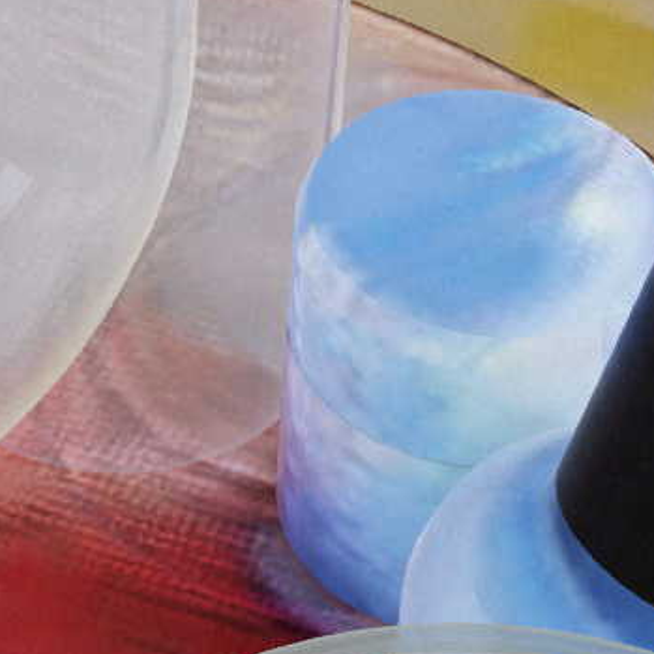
[request] What depth would a depth sensor at the camera report for the point at (x=628, y=32)?
[reply] 393mm
[request] The point at (x=559, y=349) and the point at (x=639, y=407): which of them is farther from the lens?
[reply] the point at (x=559, y=349)
[request] how far away is the point at (x=572, y=195) from the camera in this shot
[reply] 264mm
